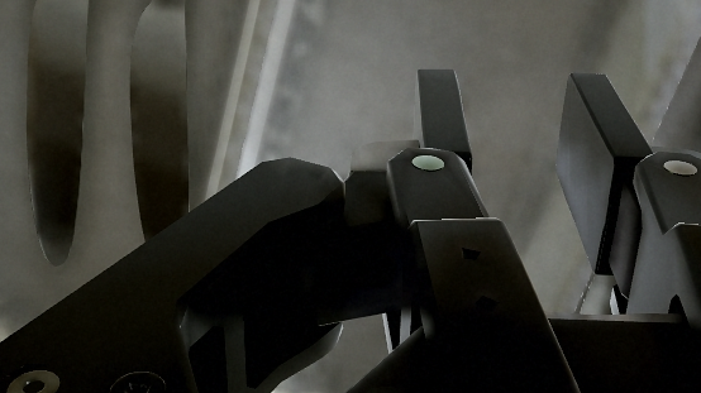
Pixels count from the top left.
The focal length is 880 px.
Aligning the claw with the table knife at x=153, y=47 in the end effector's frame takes 100 mm to the left and 32 mm down.
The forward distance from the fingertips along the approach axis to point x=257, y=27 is 83 mm.
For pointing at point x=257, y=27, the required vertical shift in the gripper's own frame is down.
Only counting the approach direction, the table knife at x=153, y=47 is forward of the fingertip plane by 126 mm.
